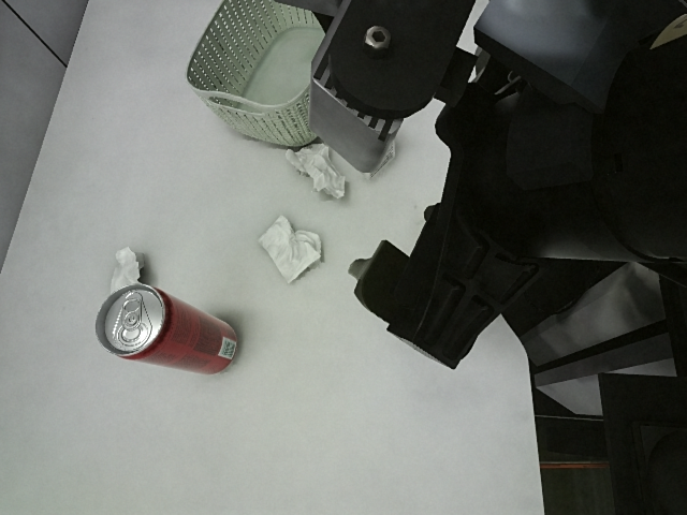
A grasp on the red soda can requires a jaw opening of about 6 cm.
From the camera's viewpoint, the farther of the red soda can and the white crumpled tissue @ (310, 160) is the white crumpled tissue.
